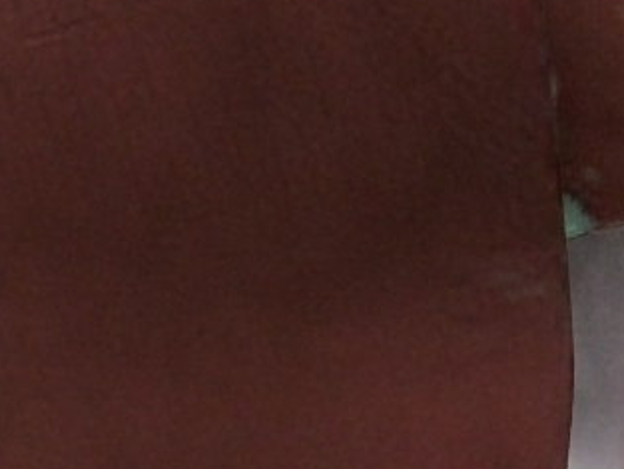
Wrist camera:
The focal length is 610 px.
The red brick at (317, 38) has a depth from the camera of 110mm.
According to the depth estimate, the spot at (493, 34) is 113mm from the camera.
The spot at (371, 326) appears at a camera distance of 105mm.
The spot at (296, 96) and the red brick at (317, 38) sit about 12mm from each other.
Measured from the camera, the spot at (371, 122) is 109mm away.
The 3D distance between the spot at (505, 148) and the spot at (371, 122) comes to 26mm.
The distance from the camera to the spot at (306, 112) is 108mm.
